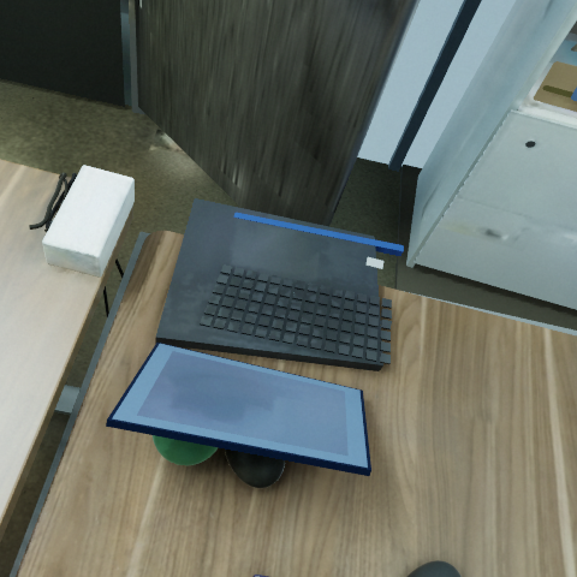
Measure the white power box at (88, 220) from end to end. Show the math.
True size ≈ 14.6 cm
Opposite edges: (67, 269), (110, 171)
Apparent size = √((110 - 67)² + (269 - 171)²) = 107 px
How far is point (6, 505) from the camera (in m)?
0.593
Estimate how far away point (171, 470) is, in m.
0.676
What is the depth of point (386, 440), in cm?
72.6
